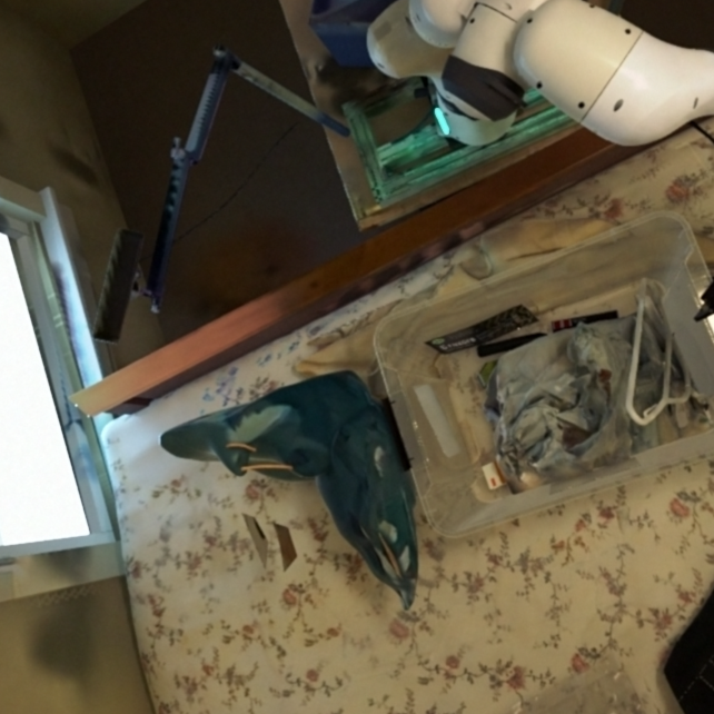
the teal bag at [358, 437] depth (from camera): 129 cm.
greater camera distance (the white hanger at [634, 368], the spot at pixel [56, 298]): The spot at pixel [56, 298].
distance the spot at pixel [584, 420] to the teal bag at [358, 437]: 39 cm.
the spot at pixel [105, 315] depth: 115 cm.
estimated depth of the spot at pixel [340, 60]: 165 cm.
far object the spot at pixel [687, 633] vs the spot at pixel [277, 561]: The spot at pixel [277, 561].
the spot at pixel [11, 676] depth value: 147 cm.
